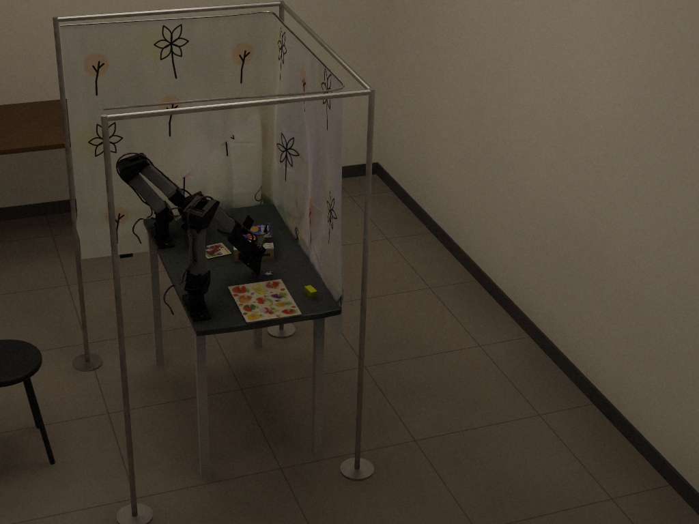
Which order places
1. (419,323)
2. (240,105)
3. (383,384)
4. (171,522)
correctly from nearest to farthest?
(240,105) < (171,522) < (383,384) < (419,323)

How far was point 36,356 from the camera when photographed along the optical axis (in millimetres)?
4598

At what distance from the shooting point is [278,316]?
436.6cm

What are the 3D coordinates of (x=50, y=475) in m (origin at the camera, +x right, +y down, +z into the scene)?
(-1.214, 0.868, 4.660)

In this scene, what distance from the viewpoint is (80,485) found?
4613 millimetres

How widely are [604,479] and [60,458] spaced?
7.383 ft

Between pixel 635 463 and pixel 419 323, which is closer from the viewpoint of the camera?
pixel 635 463

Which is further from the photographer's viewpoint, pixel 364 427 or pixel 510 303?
pixel 510 303

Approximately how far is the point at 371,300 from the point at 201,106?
94.54 inches

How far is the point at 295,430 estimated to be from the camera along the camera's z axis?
4.97 m

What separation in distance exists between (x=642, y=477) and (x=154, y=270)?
2290mm

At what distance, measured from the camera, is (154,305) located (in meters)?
5.24

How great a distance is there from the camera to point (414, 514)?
14.808 ft

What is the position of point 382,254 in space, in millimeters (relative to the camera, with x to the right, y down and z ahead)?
(186, -40, 6443)

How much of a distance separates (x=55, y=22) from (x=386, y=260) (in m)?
2.44

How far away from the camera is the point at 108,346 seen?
552.8 cm

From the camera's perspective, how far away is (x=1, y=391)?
517.2cm
